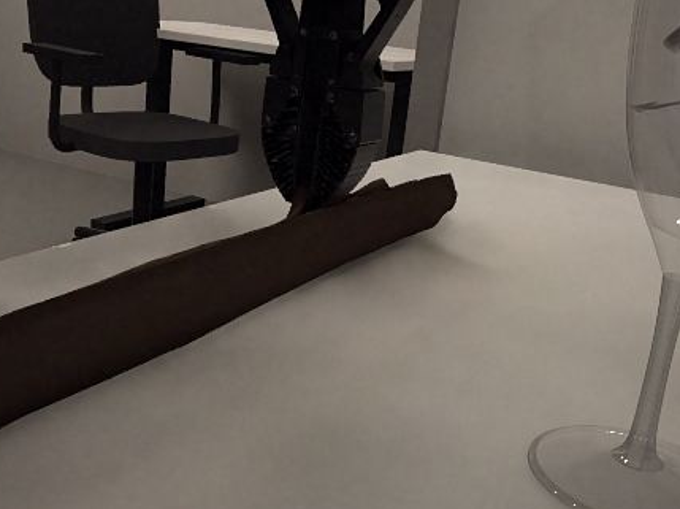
> Pick the farther one: the point at [528, 186] or the point at [183, 452].
The point at [528, 186].
> Compare the depth of the point at [311, 72] and the point at [527, 392]. Which is farther?
The point at [311, 72].
> For my depth test, please say which of the point at [30, 314] and the point at [485, 135] is the farther object.
The point at [485, 135].
> Find the distance between the point at [100, 352] and the camera. (Unit: cm)
Approximately 33.0 centimetres.
